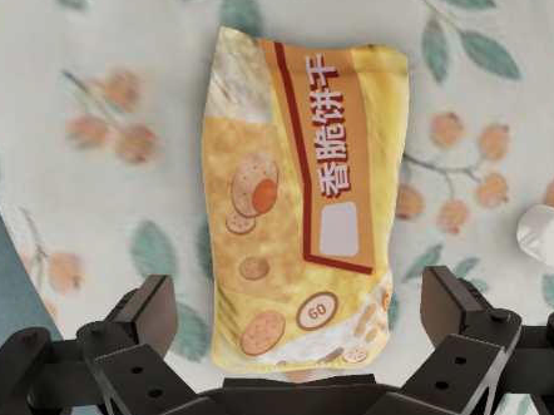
How much is the width of the yellow snack packet near 293,230?

84 mm

What is the distance between the camera and the yellow snack packet near 293,230?

190 mm

